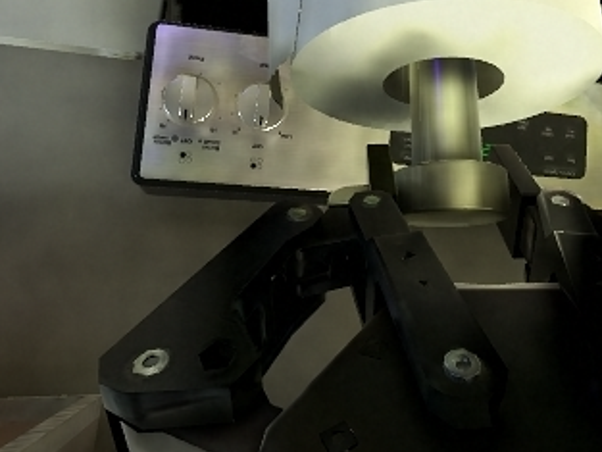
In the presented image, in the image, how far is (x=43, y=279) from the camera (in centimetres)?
56.2

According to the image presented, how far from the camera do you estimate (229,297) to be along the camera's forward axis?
0.10 meters

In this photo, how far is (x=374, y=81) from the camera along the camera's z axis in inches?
5.88

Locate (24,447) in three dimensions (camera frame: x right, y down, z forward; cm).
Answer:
(-16.5, 12.9, 36.4)

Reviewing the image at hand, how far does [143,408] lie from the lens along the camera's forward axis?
0.270ft

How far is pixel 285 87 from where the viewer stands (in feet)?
1.59

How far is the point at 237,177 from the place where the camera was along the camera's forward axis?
496 millimetres

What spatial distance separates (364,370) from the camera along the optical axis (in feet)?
0.27

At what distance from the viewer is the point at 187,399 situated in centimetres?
8.1

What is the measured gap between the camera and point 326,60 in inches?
5.37

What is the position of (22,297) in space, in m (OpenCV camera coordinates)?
(-0.271, 0.060, 0.559)

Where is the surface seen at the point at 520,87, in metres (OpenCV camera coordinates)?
(0.074, -0.047, 0.147)
